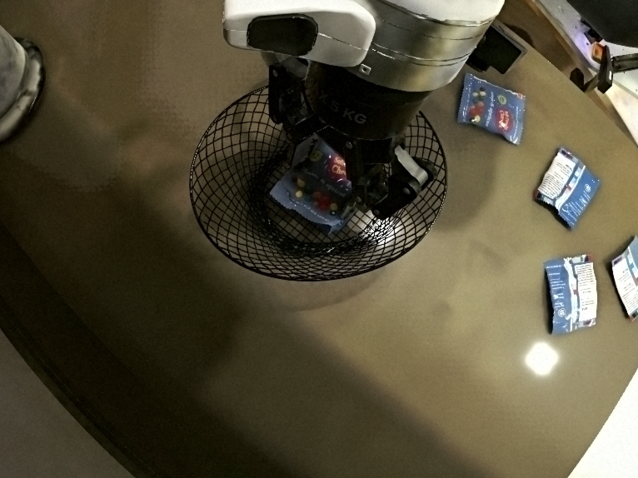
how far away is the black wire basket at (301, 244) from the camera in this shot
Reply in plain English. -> That's 16.1 in.
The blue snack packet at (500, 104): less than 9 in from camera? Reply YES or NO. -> NO
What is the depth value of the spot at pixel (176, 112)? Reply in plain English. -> Roughly 17.0 in.
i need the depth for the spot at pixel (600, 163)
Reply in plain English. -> Estimated at 17.1 in.
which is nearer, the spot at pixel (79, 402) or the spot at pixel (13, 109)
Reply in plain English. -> It looks like the spot at pixel (79, 402) is nearer.
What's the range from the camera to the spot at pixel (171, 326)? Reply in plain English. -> Roughly 15.6 in from the viewpoint.
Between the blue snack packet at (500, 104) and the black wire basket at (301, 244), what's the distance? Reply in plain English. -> roughly 10.9 in
